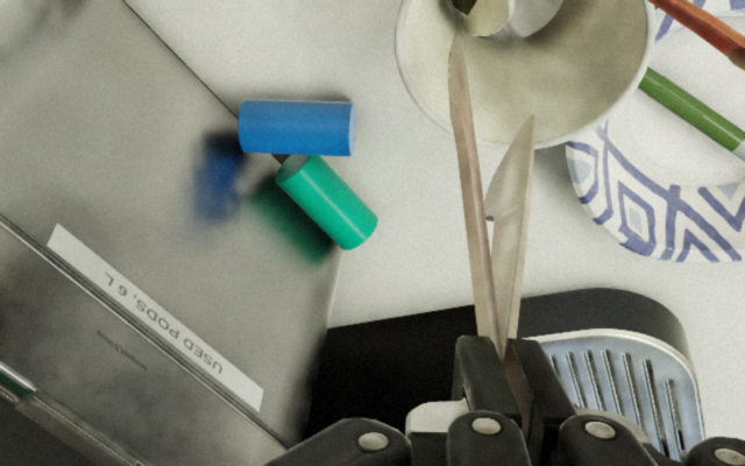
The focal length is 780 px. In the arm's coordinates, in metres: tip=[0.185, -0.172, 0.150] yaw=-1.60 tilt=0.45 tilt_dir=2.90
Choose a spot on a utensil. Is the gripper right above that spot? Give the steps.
Utensil: at (470, 178)
Going straight down, the gripper lands at: (491, 26)
Error right in the image ≈ -0.007 m
Error up in the image ≈ 0.016 m (measured parallel to the ground, though from here the point appears below the landing spot)
Image right, in the arm's axes = (cos(yaw), sin(yaw)) = (cos(-1.60), sin(-1.60)) = (-0.029, -1.000)
Image up, in the arm's axes = (-sin(yaw), cos(yaw)) = (1.000, -0.029)
Move = error right · image right + error up · image up = -0.007 · (-0.029, -1.000) + 0.016 · (1.000, -0.029) = (0.016, 0.007) m
Target = tip + move = (0.185, -0.172) + (0.016, 0.007) = (0.201, -0.165) m
Distance to move = √(0.016² + 0.007²) = 0.017 m
Lined up (within 0.02 m)? 0.017 < 0.02, so yes
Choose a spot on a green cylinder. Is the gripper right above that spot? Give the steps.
Green cylinder: at (298, 171)
Going straight down, the gripper lands at: (491, 26)
Error right in the image ≈ -0.087 m
Error up in the image ≈ -0.122 m
Image right, in the arm's axes = (cos(yaw), sin(yaw)) = (cos(-1.60), sin(-1.60)) = (-0.029, -1.000)
Image up, in the arm's axes = (-sin(yaw), cos(yaw)) = (1.000, -0.029)
Move = error right · image right + error up · image up = -0.087 · (-0.029, -1.000) + (-0.122) · (1.000, -0.029) = (-0.119, 0.091) m
Target = tip + move = (0.185, -0.172) + (-0.119, 0.091) = (0.066, -0.081) m
Distance to move = √((-0.119)² + 0.091²) = 0.150 m
Lined up (within 0.02 m)? 0.150 ≥ 0.02, so no
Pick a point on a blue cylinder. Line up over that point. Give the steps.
Blue cylinder: at (335, 138)
Going straight down, the gripper lands at: (491, 26)
Error right in the image ≈ -0.067 m
Error up in the image ≈ -0.096 m
Image right, in the arm's axes = (cos(yaw), sin(yaw)) = (cos(-1.60), sin(-1.60)) = (-0.029, -1.000)
Image up, in the arm's axes = (-sin(yaw), cos(yaw)) = (1.000, -0.029)
Move = error right · image right + error up · image up = -0.067 · (-0.029, -1.000) + (-0.096) · (1.000, -0.029) = (-0.094, 0.070) m
Target = tip + move = (0.185, -0.172) + (-0.094, 0.070) = (0.091, -0.102) m
Distance to move = √((-0.094)² + 0.070²) = 0.117 m
Already lined up (within 0.02 m)? 0.117 ≥ 0.02, so no
